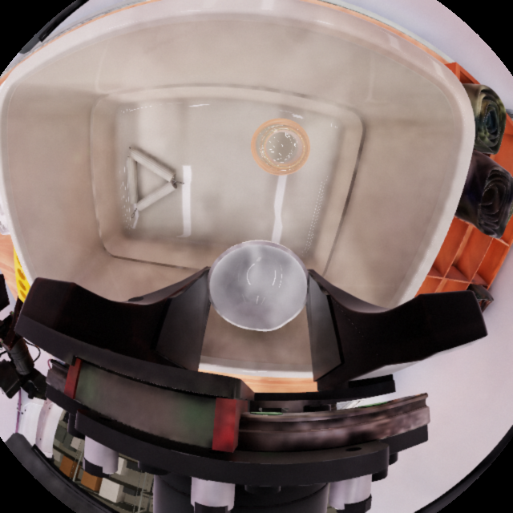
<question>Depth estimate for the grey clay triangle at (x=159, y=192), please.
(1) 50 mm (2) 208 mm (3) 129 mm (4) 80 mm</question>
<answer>2</answer>
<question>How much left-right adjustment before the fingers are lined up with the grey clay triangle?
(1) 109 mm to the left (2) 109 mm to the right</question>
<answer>1</answer>
